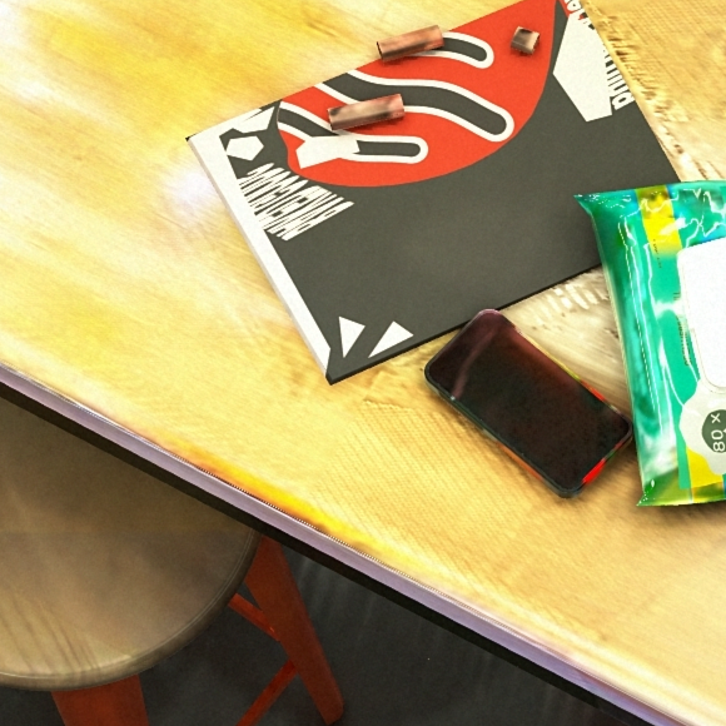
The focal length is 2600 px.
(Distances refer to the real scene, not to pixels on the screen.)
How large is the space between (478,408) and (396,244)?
0.467 feet

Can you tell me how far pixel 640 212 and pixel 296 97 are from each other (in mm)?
273

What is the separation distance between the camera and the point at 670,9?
190.1cm

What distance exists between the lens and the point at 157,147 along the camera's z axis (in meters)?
1.861

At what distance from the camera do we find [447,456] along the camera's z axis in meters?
1.752

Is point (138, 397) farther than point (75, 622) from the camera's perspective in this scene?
No

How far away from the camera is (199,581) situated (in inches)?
80.43

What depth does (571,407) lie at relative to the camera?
1.749 metres

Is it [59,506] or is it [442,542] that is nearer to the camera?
[442,542]

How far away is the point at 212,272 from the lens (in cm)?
181.6

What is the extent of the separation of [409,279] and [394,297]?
0.017m

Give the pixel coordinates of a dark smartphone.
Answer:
(498,372)

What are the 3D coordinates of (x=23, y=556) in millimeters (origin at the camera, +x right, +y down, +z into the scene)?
(-269, 153, 2057)

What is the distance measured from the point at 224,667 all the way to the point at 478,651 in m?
0.264

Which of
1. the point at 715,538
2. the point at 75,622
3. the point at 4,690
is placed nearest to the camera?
the point at 715,538

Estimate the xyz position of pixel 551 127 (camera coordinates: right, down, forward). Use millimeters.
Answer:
(134, -168, 1854)

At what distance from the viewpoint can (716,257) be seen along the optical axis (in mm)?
1746

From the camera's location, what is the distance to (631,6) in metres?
1.903
